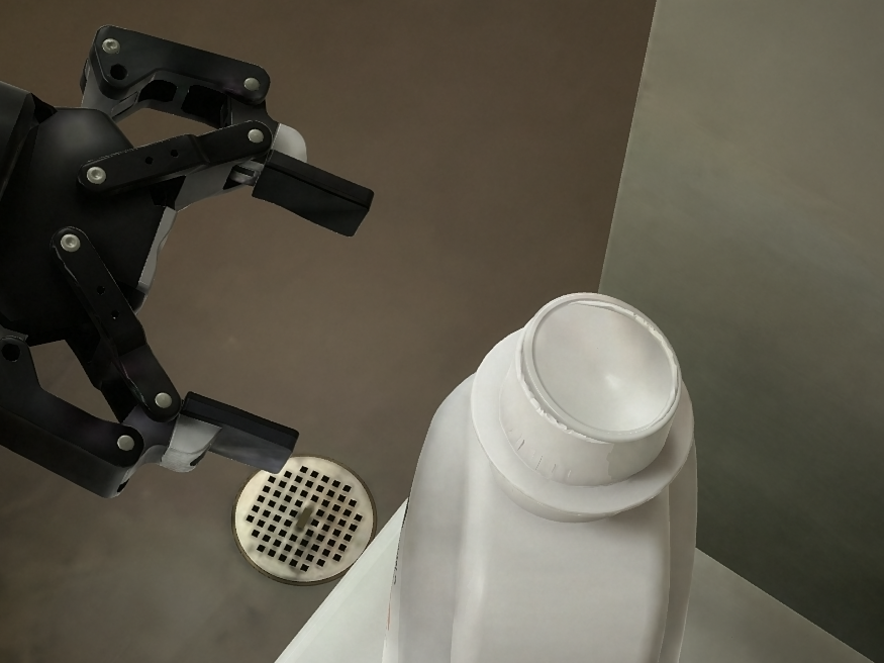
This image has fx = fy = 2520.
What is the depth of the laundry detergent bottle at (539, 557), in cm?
88.8
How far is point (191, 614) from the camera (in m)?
2.278
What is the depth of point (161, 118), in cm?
252.7
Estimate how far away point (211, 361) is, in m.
2.400
